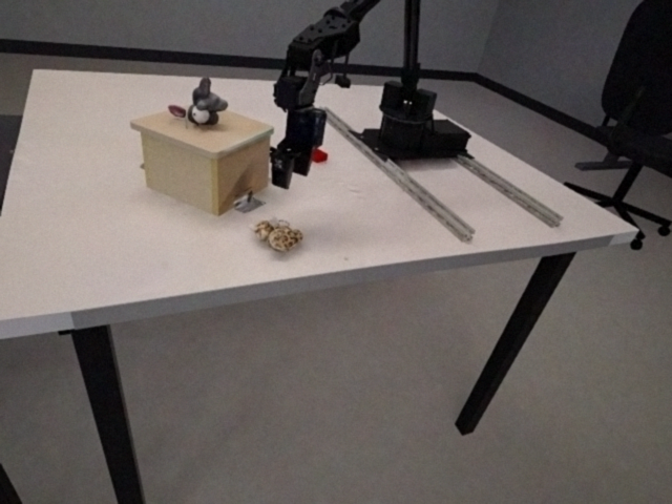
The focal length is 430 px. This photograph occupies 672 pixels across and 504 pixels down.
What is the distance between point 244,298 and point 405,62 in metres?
0.561

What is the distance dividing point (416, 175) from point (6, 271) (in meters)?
0.681

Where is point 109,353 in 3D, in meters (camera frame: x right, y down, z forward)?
(-0.300, 0.134, 0.577)

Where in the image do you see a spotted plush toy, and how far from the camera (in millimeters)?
(277, 243), 567 millimeters

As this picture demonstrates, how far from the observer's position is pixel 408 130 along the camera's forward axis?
0.889 meters

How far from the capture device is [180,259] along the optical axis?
0.548 m

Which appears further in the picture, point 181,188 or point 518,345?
point 518,345

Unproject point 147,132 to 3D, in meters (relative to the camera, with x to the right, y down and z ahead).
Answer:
(-0.265, -0.167, 0.611)

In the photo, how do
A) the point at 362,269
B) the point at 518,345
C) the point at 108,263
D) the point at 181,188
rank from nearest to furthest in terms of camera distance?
1. the point at 108,263
2. the point at 362,269
3. the point at 181,188
4. the point at 518,345

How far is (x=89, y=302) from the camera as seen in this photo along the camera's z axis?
46.7cm

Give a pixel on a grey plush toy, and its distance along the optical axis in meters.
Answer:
(206, 106), 0.614 meters

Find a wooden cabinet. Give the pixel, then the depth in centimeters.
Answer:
[219,154], 58.4 centimeters

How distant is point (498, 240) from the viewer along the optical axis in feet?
2.334

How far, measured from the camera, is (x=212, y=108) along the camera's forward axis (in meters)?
0.632

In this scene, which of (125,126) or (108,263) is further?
(125,126)

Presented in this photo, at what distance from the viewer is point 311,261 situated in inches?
23.11

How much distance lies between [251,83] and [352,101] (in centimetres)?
29.0

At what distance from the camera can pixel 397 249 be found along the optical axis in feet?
2.115

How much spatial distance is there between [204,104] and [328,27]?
20.1 centimetres

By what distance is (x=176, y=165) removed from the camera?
0.629 metres
